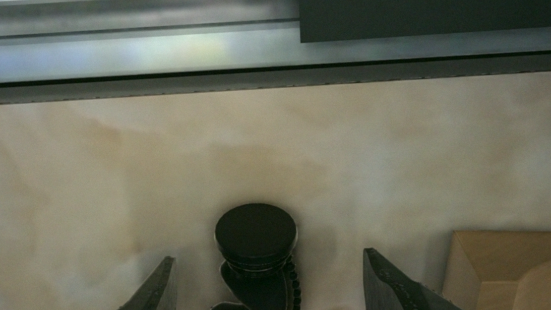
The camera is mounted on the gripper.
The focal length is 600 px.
In camera coordinates, the surface at 282,281 has a depth of 6.3 inches.
The real-world distance between the surface at 447,164 and the surface at 282,281 is approximately 2.2 inches.
The distance of the surface at 540,216 from the surface at 35,201 is about 5.6 inches.
Measured in 3D, the distance from the surface at 528,174 to the surface at 301,176 is 2.4 inches.
